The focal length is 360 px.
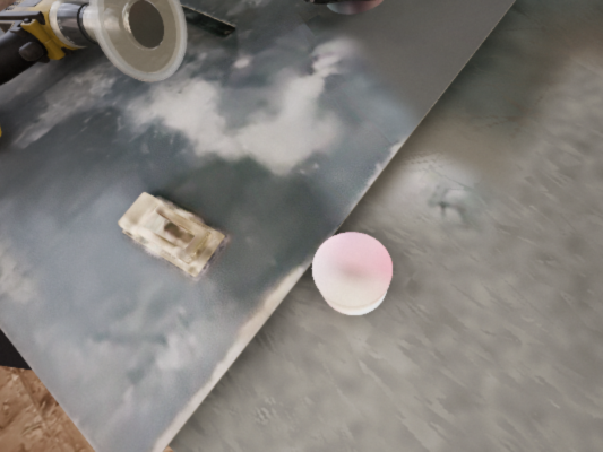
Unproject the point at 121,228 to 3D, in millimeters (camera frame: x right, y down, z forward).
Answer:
(-145, 2, 297)

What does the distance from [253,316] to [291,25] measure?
309 millimetres

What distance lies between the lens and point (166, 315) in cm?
25.5

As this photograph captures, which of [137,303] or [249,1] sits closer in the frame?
[137,303]

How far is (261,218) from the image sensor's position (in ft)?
0.918

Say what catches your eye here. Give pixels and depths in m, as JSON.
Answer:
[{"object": "short pale pink cylinder", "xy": [351, 286], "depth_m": 0.237}]

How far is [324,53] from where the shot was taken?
357mm

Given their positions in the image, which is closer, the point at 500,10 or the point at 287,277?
the point at 287,277

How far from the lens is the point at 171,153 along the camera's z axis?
32.8cm

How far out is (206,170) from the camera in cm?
31.2

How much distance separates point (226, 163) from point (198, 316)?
5.15 inches

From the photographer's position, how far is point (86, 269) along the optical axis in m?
0.285

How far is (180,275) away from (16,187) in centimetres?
20.1

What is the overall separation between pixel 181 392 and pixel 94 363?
0.068 metres

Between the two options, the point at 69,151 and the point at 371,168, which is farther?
the point at 69,151

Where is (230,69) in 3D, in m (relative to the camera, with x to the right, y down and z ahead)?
(-0.072, -0.158, 0.369)

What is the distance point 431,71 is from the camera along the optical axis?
322 millimetres

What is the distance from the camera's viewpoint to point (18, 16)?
14.91 inches
